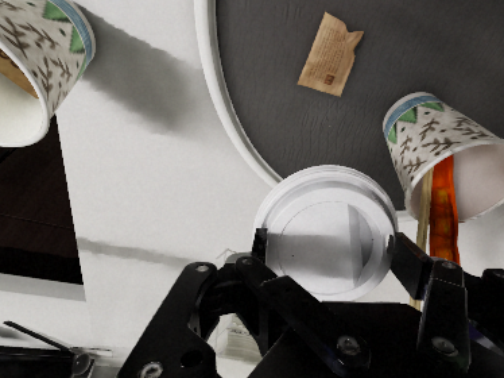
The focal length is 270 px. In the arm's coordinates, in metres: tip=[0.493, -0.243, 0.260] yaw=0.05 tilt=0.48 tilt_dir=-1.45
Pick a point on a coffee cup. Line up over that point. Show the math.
Coffee cup: pixel (500, 164)
Spot straight below the gripper: (301, 113)
Gap right in the image ≈ 0.157 m
Gap up in the image ≈ 0.004 m
Image right, in the arm's axes = (cos(yaw), sin(yaw)) = (cos(0.05), sin(0.05)) = (0.999, 0.050)
Image up, in the arm's axes = (-sin(yaw), cos(yaw)) = (-0.050, 0.999)
Move = gap right × image right + gap up × image up = 0.157 × (0.999, 0.050) + 0.004 × (-0.050, 0.999) = (0.157, 0.012) m
Target = tip + move = (0.493, -0.243) + (0.157, 0.012) = (0.650, -0.231) m
Length of the move = √(0.157² + 0.012²) = 0.157 m
Lined up before the move (within 0.02 m)? 0.157 ≥ 0.02, so no
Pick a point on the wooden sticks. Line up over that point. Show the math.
Wooden sticks: pixel (419, 226)
Spot straight below the gripper: (301, 113)
Gap right in the image ≈ 0.093 m
Gap up in the image ≈ -0.038 m
Image right, in the arm's axes = (cos(yaw), sin(yaw)) = (cos(0.05), sin(0.05)) = (0.999, 0.050)
Image up, in the arm's axes = (-sin(yaw), cos(yaw)) = (-0.050, 0.999)
Move = gap right × image right + gap up × image up = 0.093 × (0.999, 0.050) + (-0.038) × (-0.050, 0.999) = (0.095, -0.033) m
Target = tip + move = (0.493, -0.243) + (0.095, -0.033) = (0.588, -0.276) m
Length of the move = √(0.095² + (-0.033)²) = 0.101 m
Lined up before the move (within 0.02 m)? 0.101 ≥ 0.02, so no
